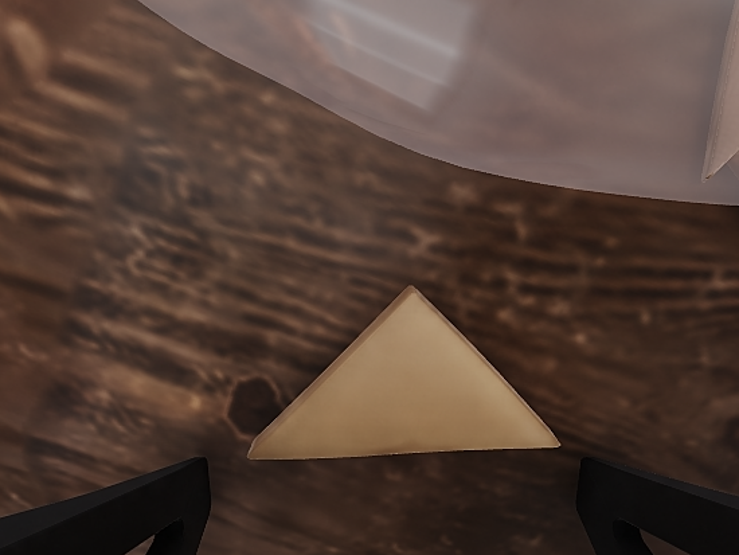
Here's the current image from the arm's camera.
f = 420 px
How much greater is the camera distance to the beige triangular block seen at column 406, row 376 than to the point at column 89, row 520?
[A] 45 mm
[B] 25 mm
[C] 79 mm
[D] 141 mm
B

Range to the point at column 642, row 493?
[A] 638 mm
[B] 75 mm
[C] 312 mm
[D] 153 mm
B

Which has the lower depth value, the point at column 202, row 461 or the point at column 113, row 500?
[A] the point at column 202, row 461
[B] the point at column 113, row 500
B

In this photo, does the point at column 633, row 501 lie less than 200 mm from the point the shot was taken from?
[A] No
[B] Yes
B

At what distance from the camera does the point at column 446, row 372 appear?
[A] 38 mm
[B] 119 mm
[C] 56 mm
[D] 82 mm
D

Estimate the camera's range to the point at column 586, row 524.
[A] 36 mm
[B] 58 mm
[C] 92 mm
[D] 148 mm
C

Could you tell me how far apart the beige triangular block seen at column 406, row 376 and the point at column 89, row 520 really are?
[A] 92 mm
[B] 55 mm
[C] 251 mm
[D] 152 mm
B

